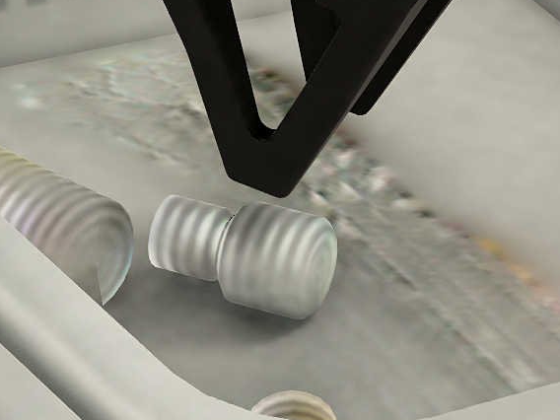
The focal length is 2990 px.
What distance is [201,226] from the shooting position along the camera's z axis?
678 mm

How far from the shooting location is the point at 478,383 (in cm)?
65.9

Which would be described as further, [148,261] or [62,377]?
[148,261]

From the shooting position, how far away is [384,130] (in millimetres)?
762

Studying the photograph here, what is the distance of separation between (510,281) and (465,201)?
0.039 m

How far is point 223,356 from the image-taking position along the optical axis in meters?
0.665

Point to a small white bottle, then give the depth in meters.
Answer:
(267, 245), 0.668 meters

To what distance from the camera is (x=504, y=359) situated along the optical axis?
0.667 m

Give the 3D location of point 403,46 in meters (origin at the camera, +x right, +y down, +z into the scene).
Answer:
(0.028, -0.036, 0.667)

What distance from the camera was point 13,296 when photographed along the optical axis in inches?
19.15

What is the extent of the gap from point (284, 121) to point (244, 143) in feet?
0.044

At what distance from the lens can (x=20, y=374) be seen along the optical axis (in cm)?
46.5

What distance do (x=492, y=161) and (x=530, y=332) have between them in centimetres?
8.2

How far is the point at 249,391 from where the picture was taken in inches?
25.70

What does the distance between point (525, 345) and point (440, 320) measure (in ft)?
0.070

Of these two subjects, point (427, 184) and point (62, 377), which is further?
point (427, 184)

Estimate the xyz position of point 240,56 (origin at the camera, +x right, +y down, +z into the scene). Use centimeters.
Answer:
(-0.8, -3.2, 63.4)

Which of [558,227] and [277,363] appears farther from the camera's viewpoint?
[558,227]
